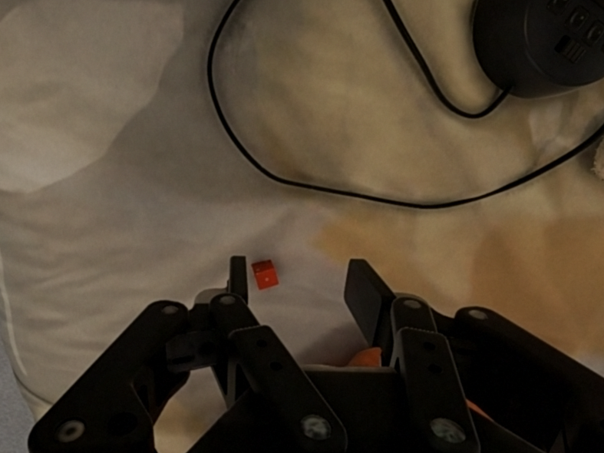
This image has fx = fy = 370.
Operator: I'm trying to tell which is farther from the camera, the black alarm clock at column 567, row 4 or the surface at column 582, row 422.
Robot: The black alarm clock at column 567, row 4.
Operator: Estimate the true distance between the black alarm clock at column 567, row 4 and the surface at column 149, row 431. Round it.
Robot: Roughly 11 inches.
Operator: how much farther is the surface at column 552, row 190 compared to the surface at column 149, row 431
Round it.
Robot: Roughly 10 inches.
